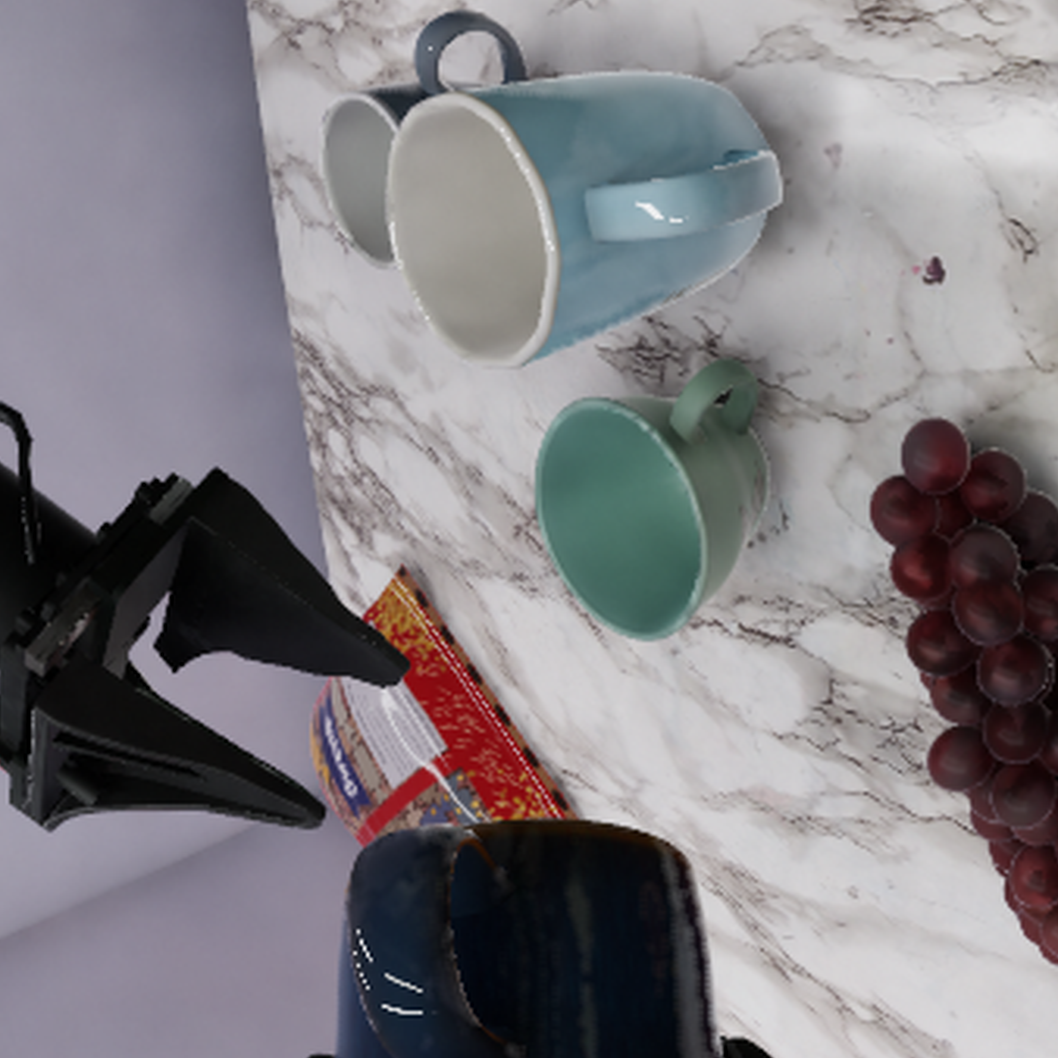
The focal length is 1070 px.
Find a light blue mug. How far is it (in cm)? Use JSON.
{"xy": [514, 255], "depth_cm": 35.8}
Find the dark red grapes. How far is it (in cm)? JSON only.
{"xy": [946, 552], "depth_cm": 27.9}
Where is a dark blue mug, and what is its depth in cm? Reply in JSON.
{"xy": [536, 937], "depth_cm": 14.3}
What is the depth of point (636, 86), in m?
0.309
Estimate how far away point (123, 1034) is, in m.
0.661
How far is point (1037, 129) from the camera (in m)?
0.259
